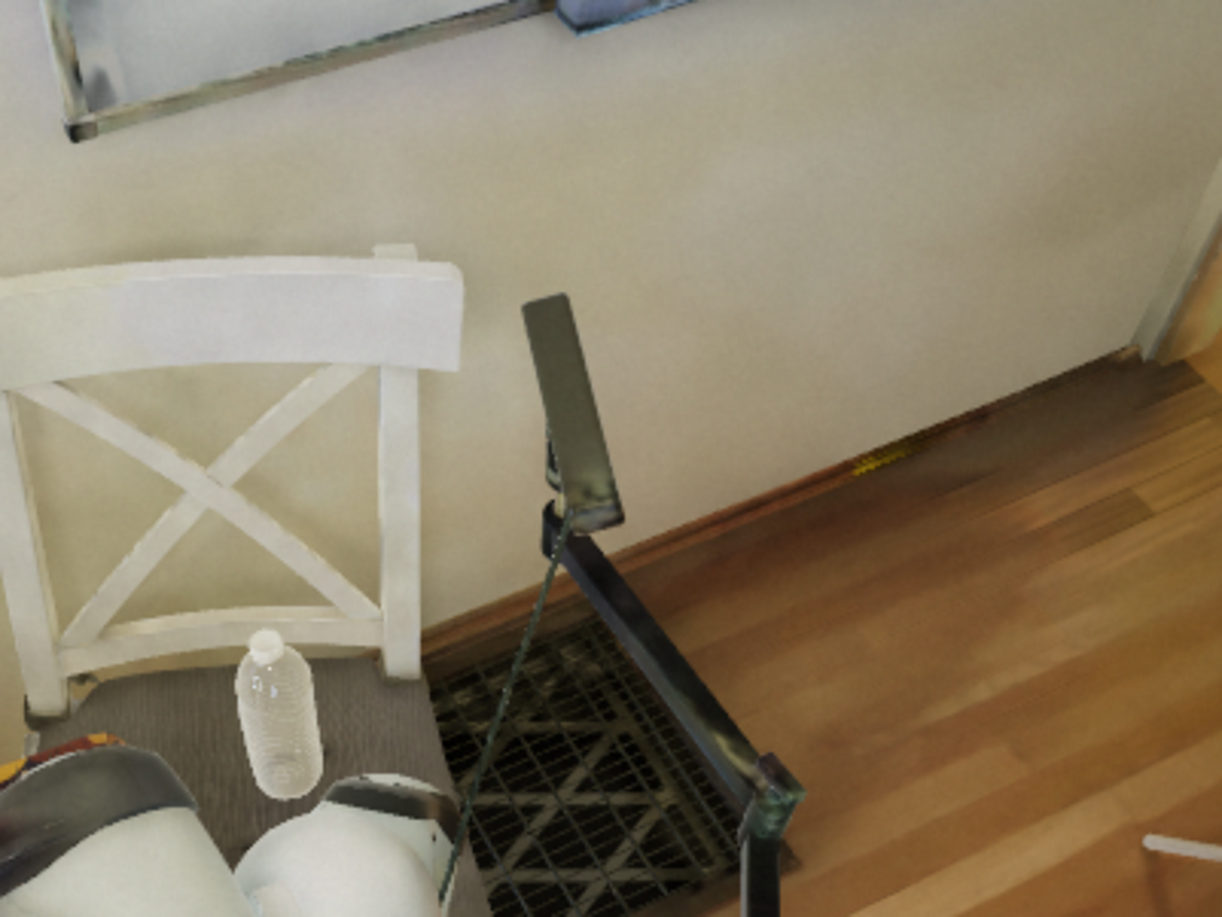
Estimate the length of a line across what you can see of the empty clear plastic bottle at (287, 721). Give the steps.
Real size ≈ 6.1 cm
Edges: (244, 728), (316, 718)
Size in the image = √((316 − 244)² + (728 − 718)²) = 73 px
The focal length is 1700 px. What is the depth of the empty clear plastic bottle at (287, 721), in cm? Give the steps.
Distance = focal length × real size / size in the image = 1700 × 6.1 / 73 = 142.1 cm
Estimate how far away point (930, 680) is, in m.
2.218
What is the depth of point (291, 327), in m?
1.351
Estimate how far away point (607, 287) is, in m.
1.873
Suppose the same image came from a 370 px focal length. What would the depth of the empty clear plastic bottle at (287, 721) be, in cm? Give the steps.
Distance = focal length × real size / size in the image = 370 × 6.1 / 73 = 30.9 cm
